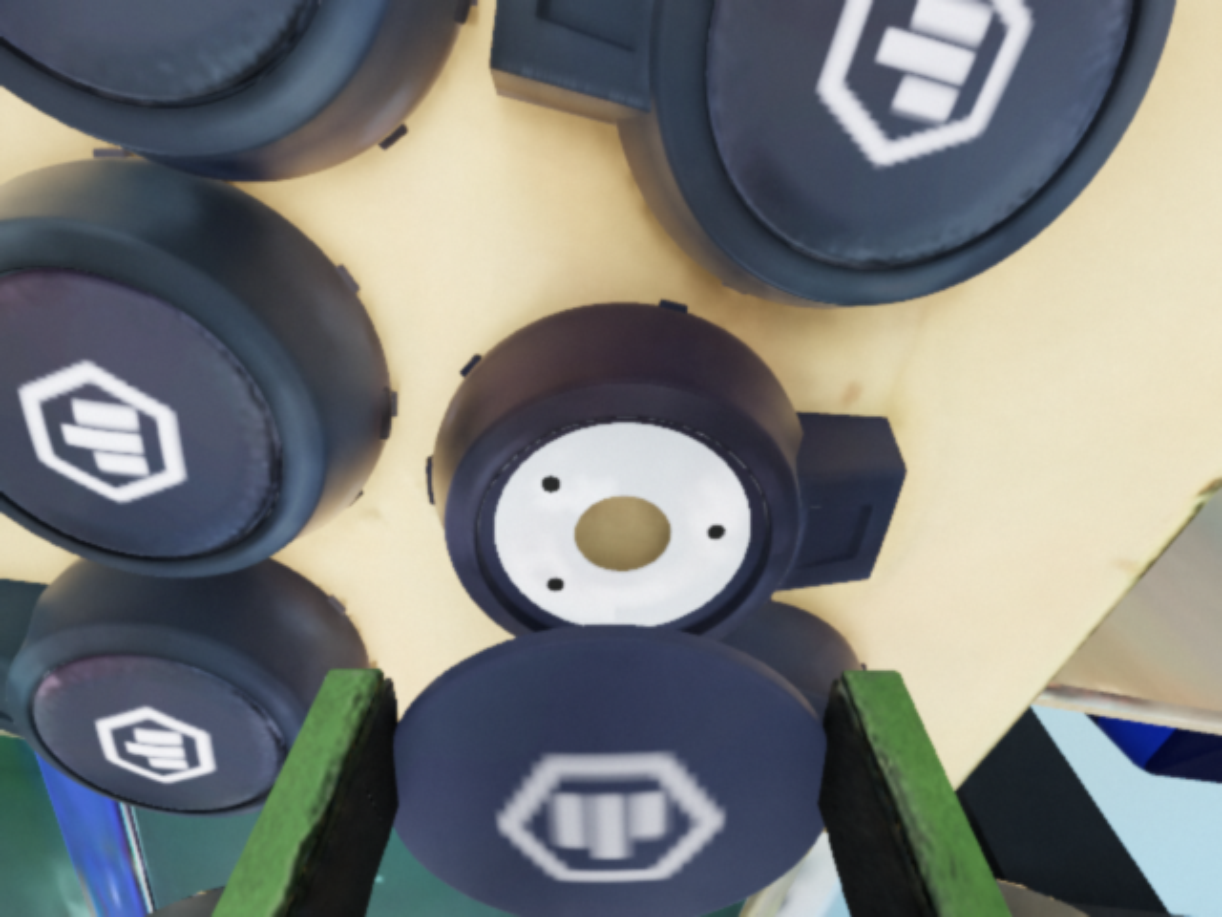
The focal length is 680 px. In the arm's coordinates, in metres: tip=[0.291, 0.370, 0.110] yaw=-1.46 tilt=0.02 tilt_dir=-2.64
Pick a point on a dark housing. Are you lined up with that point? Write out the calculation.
Dark housing: pixel (659, 402)
Going straight down, the gripper lands at: (608, 484)
Error right in the image ~ 0.010 m
Error up in the image ~ 0.022 m
Image right, in the arm's axes = (cos(yaw), sin(yaw)) = (cos(-1.46), sin(-1.46)) = (0.111, -0.994)
Image up, in the arm's axes = (-sin(yaw), cos(yaw)) = (0.994, 0.111)
Move = error right * image right + error up * image up = 0.010 * (0.111, -0.994) + 0.022 * (0.994, 0.111) = (0.023, -0.007) m
Goal = tip + move = (0.291, 0.370) + (0.023, -0.007) = (0.314, 0.363) m
Distance to move = sqrt(0.023**2 + (-0.007)**2) = 0.024 m
Lined up (within 0.02 m)? 0.024 >= 0.02, so no
